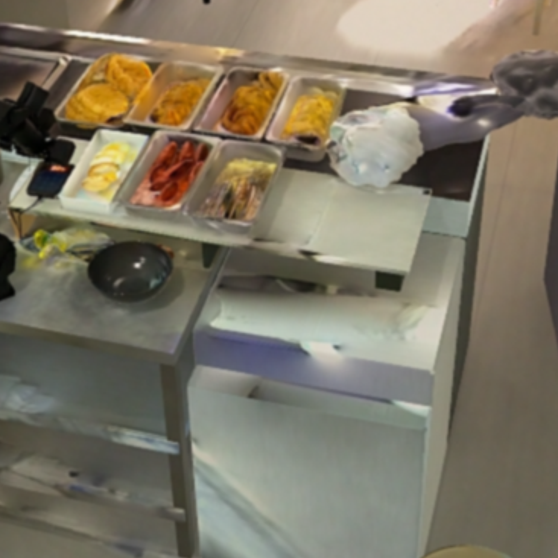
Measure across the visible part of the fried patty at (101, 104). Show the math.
True size ≈ 16.2 cm
Edge pixels: (66, 104), (127, 104)
Apparent size = 127 − 66 = 61 px
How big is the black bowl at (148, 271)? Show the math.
True size ≈ 19.6 cm
Edge pixels: (87, 272), (171, 272)
Apparent size = 171 − 87 = 84 px
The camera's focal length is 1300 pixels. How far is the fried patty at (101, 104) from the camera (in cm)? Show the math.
Depth = focal length × true size ÷ apparent size = 1300 × 16.2 ÷ 61 = 345.2 cm
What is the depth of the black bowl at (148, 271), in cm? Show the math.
Depth = focal length × true size ÷ apparent size = 1300 × 19.6 ÷ 84 = 303.3 cm
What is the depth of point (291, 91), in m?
3.44
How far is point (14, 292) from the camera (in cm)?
304.2
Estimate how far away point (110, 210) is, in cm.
310.7
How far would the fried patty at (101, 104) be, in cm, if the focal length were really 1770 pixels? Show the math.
Depth = focal length × true size ÷ apparent size = 1770 × 16.2 ÷ 61 = 470.1 cm
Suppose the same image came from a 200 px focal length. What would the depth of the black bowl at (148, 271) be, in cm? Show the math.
Depth = focal length × true size ÷ apparent size = 200 × 19.6 ÷ 84 = 46.7 cm
